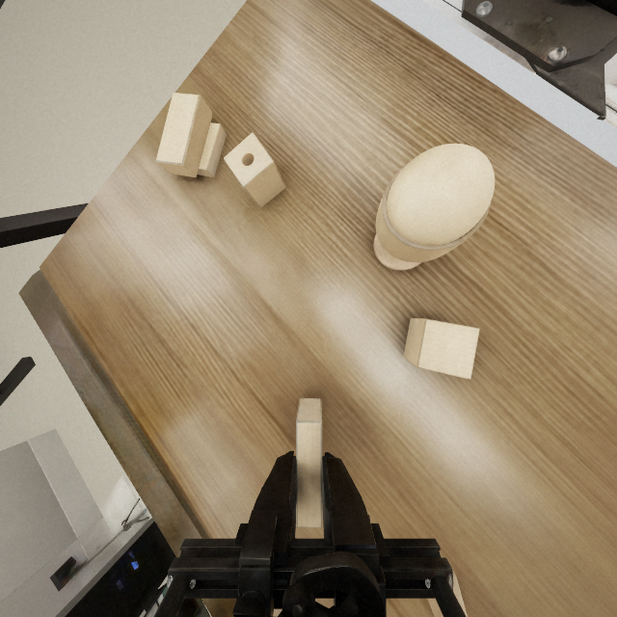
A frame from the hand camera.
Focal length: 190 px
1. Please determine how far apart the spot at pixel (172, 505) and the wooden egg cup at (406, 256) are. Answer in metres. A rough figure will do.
About 0.29 metres.
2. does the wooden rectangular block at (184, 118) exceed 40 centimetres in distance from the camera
No.
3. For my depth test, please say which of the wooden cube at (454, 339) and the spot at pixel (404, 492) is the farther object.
The spot at pixel (404, 492).
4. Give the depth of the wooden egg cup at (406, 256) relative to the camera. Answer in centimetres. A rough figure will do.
About 11 centimetres.
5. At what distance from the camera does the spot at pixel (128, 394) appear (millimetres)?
About 196 millimetres.
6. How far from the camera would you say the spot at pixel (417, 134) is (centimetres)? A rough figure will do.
About 15 centimetres.
